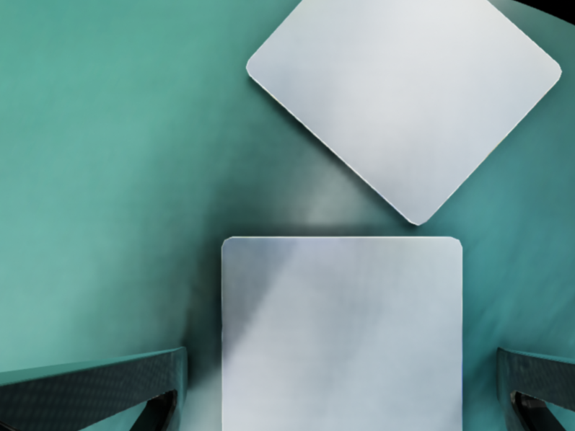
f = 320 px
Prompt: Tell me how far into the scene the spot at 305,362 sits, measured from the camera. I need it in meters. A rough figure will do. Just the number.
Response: 0.09

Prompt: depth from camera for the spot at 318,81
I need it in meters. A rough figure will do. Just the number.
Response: 0.09

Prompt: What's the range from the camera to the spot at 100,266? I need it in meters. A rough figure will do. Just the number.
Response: 0.10

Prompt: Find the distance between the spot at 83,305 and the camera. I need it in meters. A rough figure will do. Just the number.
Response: 0.10

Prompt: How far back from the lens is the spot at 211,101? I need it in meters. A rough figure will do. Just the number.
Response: 0.09

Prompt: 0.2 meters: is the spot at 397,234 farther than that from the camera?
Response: No

